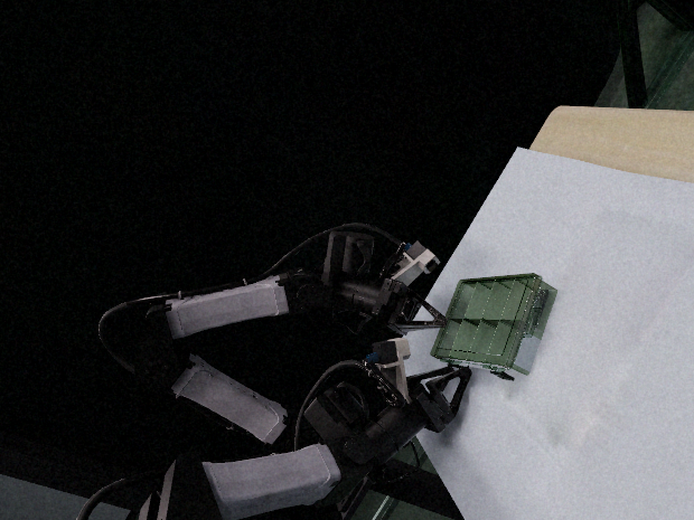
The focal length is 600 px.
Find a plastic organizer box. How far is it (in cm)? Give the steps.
Position in the image: (474, 332)
Opposite edges: (478, 367), (510, 275)
Size in the image = sqrt((510 - 478)^2 + (367 - 275)^2) = 97 px
Actual size ≈ 13.7 cm
Distance from the camera = focal length * actual size / size in the image = 600 * 13.7 / 97 = 84.7 cm
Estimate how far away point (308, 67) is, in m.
1.72
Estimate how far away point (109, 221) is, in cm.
170.5
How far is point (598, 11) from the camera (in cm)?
202.2
